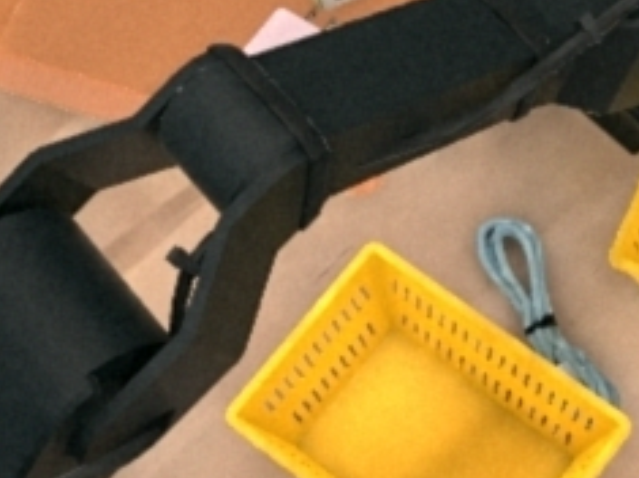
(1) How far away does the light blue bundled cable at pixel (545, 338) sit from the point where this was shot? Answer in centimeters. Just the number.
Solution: 66.5
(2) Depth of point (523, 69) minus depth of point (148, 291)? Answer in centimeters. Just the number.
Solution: -26.4
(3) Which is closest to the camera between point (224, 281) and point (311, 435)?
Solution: point (224, 281)
